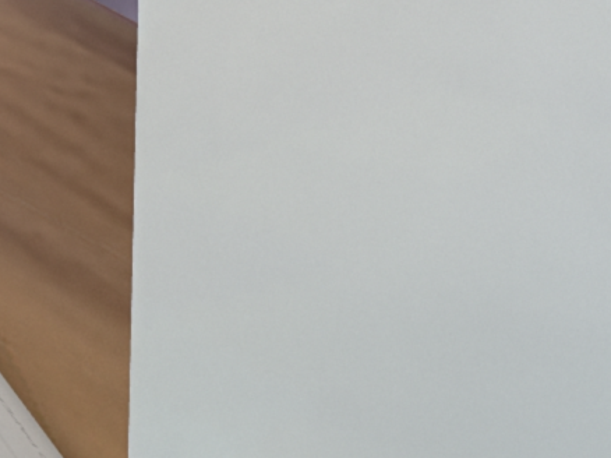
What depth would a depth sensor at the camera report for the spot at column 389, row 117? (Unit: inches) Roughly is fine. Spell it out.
seven inches
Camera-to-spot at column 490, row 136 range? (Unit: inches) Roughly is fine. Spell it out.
seven inches
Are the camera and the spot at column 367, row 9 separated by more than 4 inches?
yes
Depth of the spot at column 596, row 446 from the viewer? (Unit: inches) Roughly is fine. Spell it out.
seven inches
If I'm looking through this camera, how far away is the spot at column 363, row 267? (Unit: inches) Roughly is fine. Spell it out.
seven inches
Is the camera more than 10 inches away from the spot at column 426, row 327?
no
